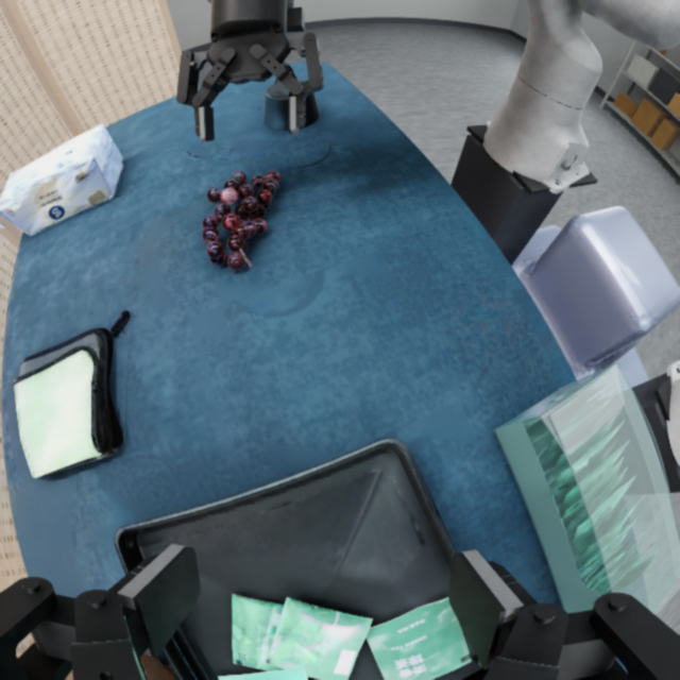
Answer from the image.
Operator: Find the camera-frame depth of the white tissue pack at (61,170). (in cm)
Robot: 32.5
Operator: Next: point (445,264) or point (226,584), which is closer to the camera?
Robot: point (226,584)
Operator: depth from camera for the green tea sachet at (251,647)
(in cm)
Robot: 20.0
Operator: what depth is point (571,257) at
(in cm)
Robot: 41.1
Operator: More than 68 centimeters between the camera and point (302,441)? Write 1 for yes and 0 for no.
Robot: 0
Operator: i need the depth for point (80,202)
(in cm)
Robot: 38.3
